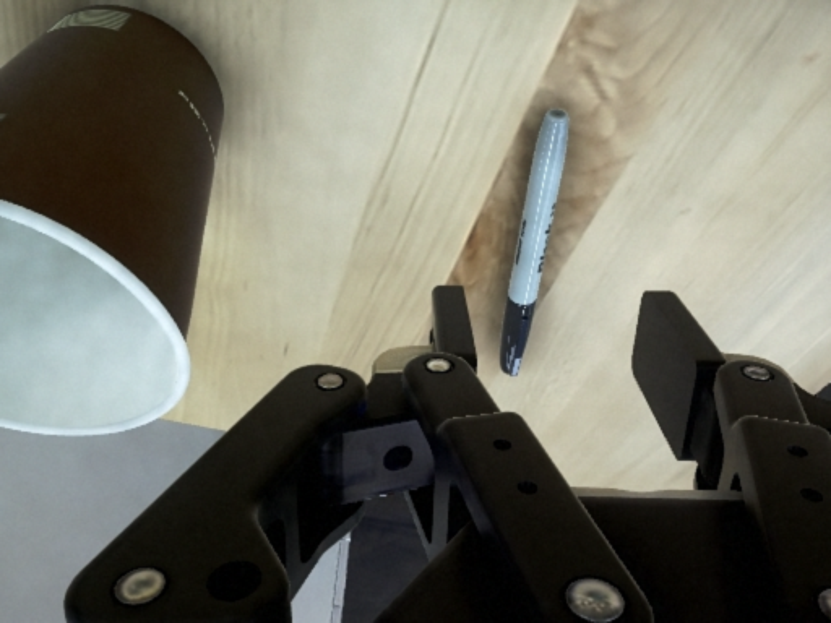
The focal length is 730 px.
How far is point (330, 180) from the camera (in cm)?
27.2
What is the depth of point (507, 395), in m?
0.367
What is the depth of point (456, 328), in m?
0.145
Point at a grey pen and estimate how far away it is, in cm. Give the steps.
Pixel: (552, 135)
Endpoints: (524, 203), (555, 209)
Size in the image = sqrt((555 - 524)**2 + (209 - 203)**2) = 32 px
Actual size ~ 1.1 cm
Depth = focal length * actual size / size in the image = 730 * 1.1 / 32 = 25.1 cm
